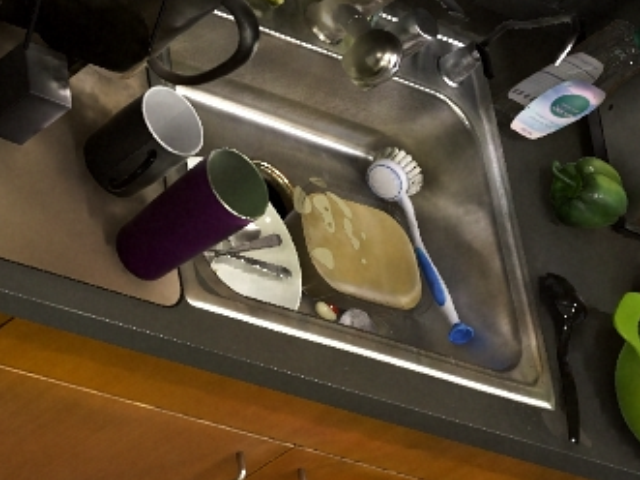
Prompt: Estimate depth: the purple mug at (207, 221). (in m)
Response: 3.71

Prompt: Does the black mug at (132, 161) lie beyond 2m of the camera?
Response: Yes.

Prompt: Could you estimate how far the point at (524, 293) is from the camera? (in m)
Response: 4.26

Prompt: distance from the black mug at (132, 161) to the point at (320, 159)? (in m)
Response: 0.58

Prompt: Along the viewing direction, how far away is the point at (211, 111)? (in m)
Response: 4.24

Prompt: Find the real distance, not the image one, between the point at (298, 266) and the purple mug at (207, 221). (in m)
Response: 0.46

